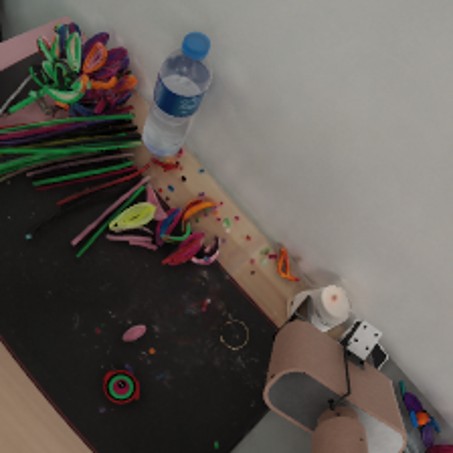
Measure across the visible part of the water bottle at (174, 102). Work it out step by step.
Physical span ≈ 5.7 cm
Opposite edges: (154, 95), (197, 110)
Apparent span = √((197 − 154)² + (110 − 95)²) = 46 px
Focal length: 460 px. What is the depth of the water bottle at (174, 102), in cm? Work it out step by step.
Depth = focal length × physical span / apparent span = 460 × 5.7 / 46 = 57.0 cm
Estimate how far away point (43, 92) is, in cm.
61.2
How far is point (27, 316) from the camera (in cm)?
53.2
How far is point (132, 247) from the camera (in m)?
0.604
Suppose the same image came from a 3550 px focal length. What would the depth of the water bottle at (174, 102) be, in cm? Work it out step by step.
Depth = focal length × physical span / apparent span = 3550 × 5.7 / 46 = 439.9 cm
